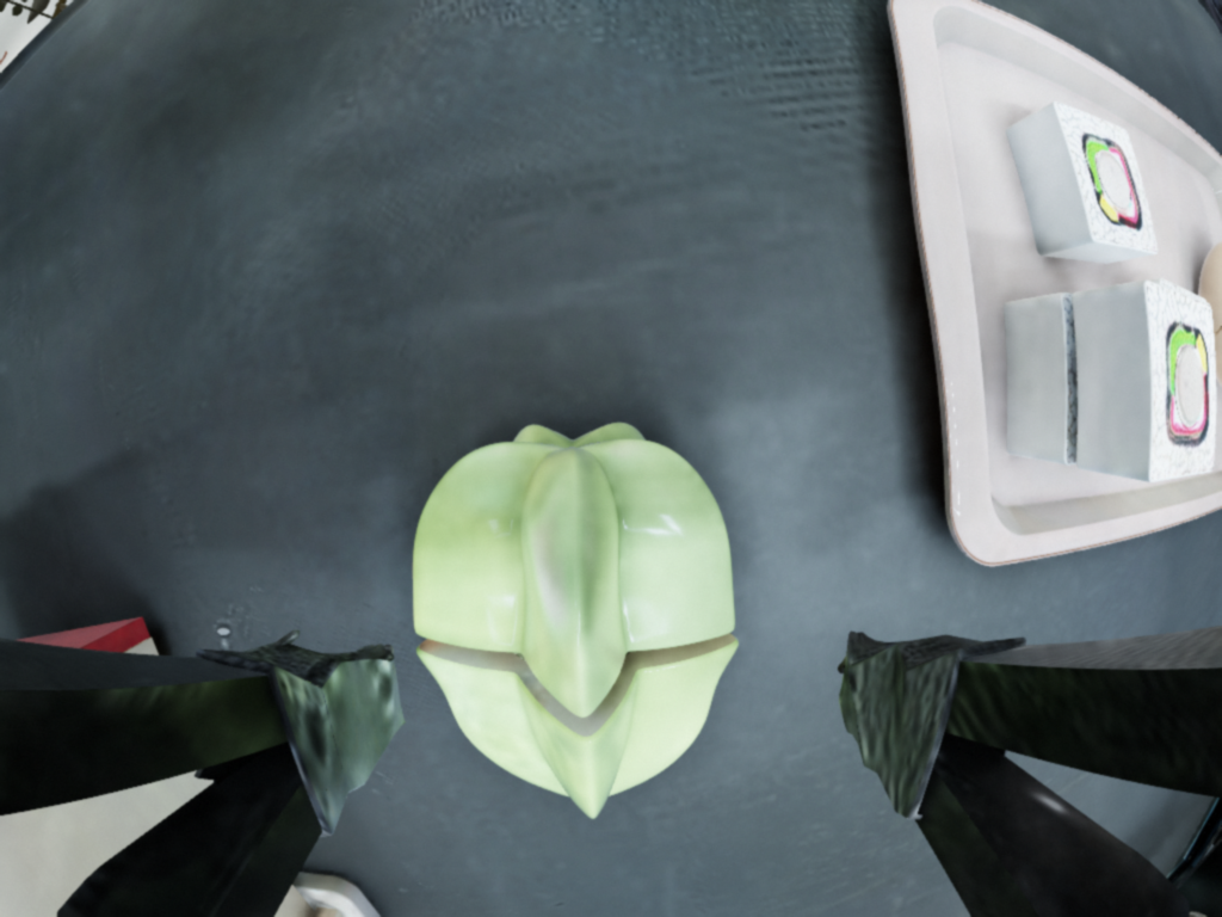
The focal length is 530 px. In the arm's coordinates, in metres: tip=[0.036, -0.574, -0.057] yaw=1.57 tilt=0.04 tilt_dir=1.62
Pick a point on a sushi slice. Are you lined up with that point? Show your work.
Sushi slice: pixel (1094, 171)
Where the gripper would land: (609, 606)
Gap right in the picture: about 0.116 m
Gap up in the picture: about 0.101 m
Picture right, in the arm's axes = (cos(yaw), sin(yaw)) = (cos(1.57), sin(1.57)) = (0.001, 1.000)
Picture up, in the arm's axes = (-sin(yaw), cos(yaw)) = (-1.000, 0.001)
Move = gap right * picture right + gap up * picture up = 0.116 * (0.001, 1.000) + 0.101 * (-1.000, 0.001) = (-0.101, 0.116) m
New position = tip + move = (0.036, -0.574) + (-0.101, 0.116) = (-0.065, -0.458) m
Distance to move = sqrt((-0.101)^2 + 0.116^2) = 0.154 m
Lined up (within 0.02 m)? 0.154 >= 0.02, so no
